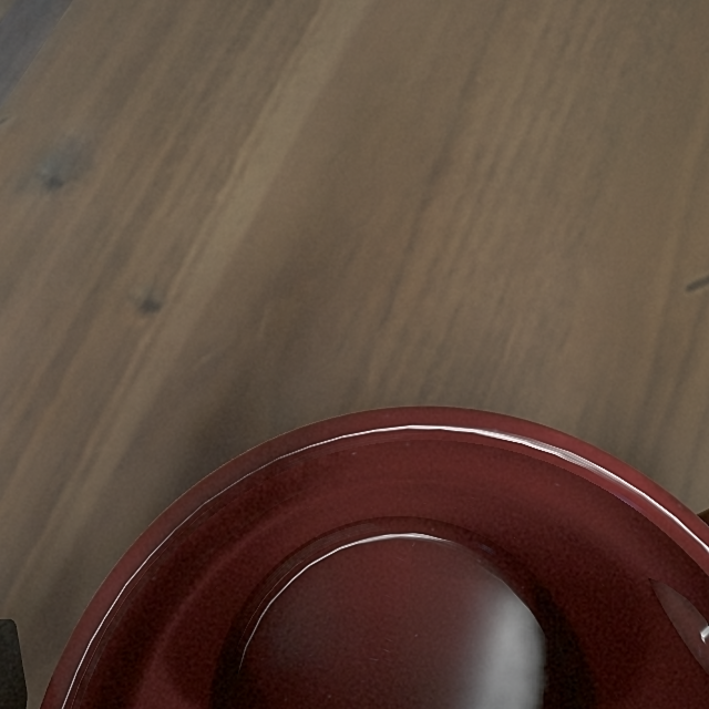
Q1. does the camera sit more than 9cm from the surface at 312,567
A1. yes

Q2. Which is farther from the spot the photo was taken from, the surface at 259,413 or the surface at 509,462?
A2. the surface at 259,413

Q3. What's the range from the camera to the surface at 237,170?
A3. ~19.2cm

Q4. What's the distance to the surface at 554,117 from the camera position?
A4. ~19.5cm

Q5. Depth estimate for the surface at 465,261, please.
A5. ~18.3cm

